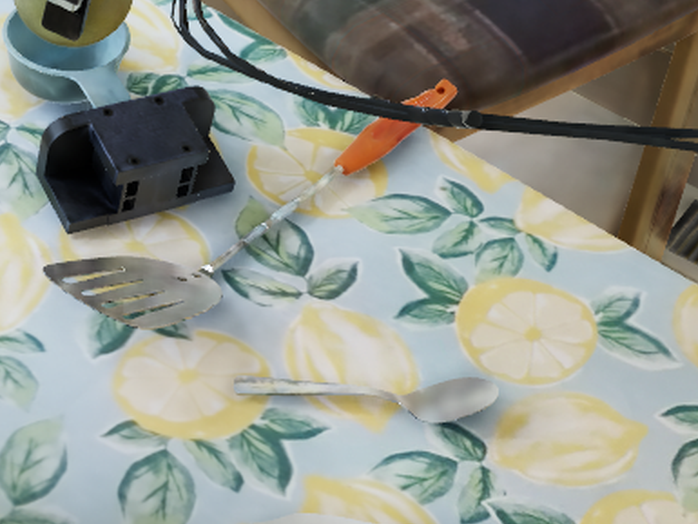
the spot at 26,49 camera depth: 49.7 inches
more remote of the spot at 512,66 and the spoon at 437,408: The spot at 512,66
the spatula at 180,281 depth: 45.0 inches
